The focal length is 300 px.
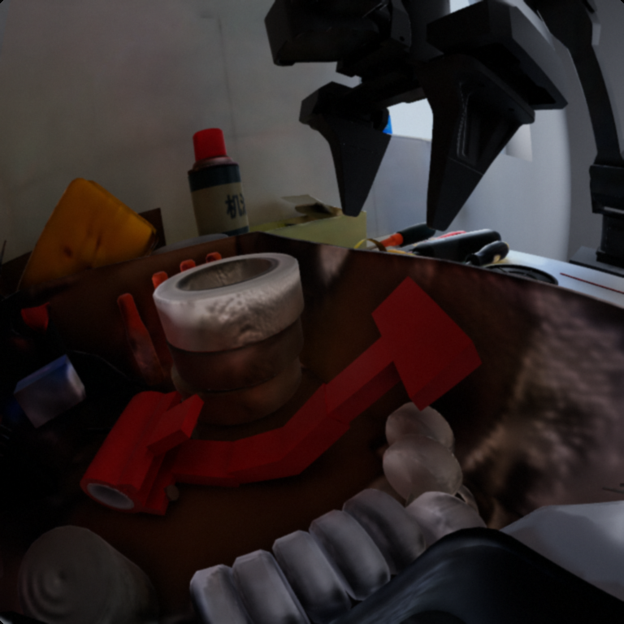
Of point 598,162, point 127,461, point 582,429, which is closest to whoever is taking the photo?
point 582,429

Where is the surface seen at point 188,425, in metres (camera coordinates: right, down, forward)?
(-0.044, 0.040, 0.096)

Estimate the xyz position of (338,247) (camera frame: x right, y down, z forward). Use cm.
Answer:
(1.4, -3.4, 15.5)

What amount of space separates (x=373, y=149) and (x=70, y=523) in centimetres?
28.4

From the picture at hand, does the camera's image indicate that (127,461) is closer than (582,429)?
No

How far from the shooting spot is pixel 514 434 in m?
0.080

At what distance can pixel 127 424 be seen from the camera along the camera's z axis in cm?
11.0

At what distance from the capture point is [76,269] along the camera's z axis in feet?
0.525

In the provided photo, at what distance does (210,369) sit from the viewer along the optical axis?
128 mm

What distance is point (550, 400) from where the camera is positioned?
71mm

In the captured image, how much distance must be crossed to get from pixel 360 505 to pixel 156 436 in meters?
0.079

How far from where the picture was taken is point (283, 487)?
0.344ft

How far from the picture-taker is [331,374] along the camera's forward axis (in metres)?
0.163

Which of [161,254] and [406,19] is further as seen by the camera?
[161,254]

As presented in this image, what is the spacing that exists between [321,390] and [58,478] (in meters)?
0.150

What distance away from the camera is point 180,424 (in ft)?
0.311

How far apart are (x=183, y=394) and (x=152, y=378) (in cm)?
5.4

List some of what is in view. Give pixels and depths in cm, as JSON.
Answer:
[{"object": "red plastic bracket", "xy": [430, 345], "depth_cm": 7.4}, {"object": "greyish white rounded lobe", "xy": [435, 462], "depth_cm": 7.6}, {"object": "white tape roll", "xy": [227, 321], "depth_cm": 11.8}]
